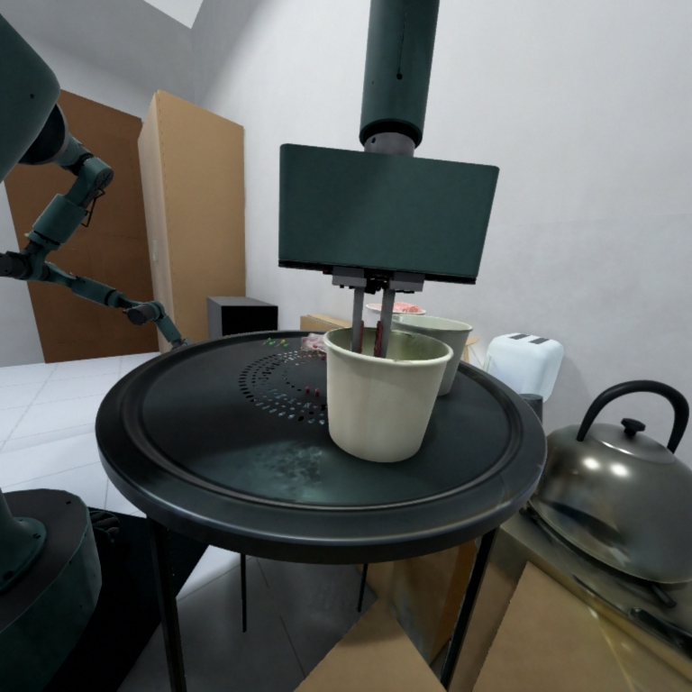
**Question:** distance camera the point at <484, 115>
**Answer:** about 698 millimeters

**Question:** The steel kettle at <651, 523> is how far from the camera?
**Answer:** about 357 millimeters

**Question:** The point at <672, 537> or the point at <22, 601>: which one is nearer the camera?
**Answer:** the point at <672, 537>

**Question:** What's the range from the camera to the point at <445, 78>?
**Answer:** about 760 millimeters

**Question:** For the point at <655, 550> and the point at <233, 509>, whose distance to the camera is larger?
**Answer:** the point at <655, 550>

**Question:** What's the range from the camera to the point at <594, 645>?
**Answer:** about 330 millimeters

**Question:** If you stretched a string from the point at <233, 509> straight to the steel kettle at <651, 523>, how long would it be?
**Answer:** about 546 millimeters

